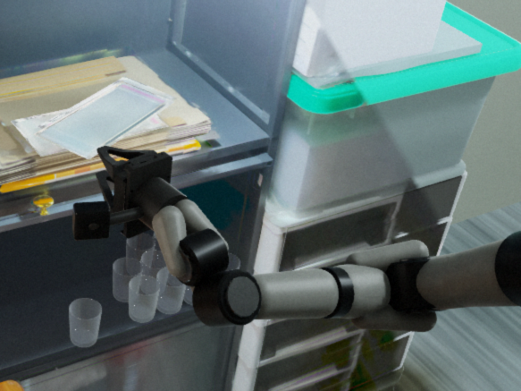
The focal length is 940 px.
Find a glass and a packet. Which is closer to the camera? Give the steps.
Glass: at (89, 327), depth: about 145.2 cm
Packet: at (72, 129), depth: about 127.9 cm
Compare the depths: 127.9 < 145.2
Closer: packet
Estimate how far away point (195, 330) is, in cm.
162.0
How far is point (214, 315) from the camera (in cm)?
107.2
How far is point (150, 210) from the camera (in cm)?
111.5
